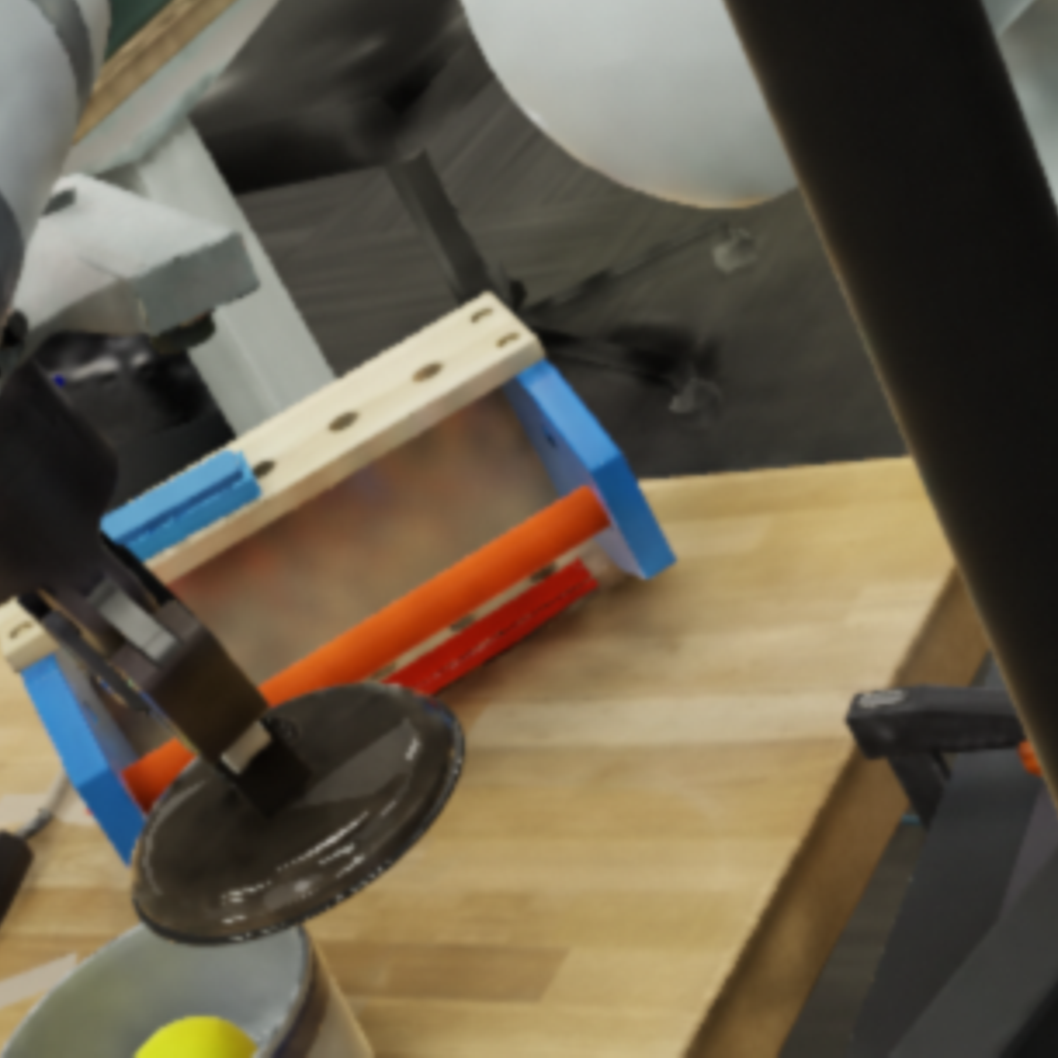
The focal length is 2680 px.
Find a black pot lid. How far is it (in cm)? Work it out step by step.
Position in the image: (227, 851)
Edges: (138, 916), (450, 709)
Apparent size = sqrt((450 - 138)^2 + (916 - 709)^2) = 374 px
Actual size ≈ 12.3 cm
Depth = focal length * actual size / apparent size = 2680 * 12.3 / 374 = 88.1 cm
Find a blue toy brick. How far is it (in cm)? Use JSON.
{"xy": [237, 483], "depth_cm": 109.0}
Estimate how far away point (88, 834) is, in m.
1.168
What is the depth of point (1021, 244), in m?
0.313
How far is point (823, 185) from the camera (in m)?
0.310
